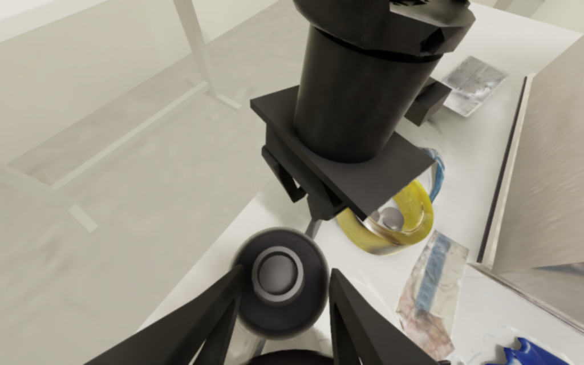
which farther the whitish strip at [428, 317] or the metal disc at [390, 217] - The metal disc
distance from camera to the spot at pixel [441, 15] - 2.9 inches
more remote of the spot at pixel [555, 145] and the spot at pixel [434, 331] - The spot at pixel [555, 145]
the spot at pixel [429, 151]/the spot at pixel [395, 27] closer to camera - The spot at pixel [395, 27]
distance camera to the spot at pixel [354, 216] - 8.5 inches
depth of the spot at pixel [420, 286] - 9.0 inches
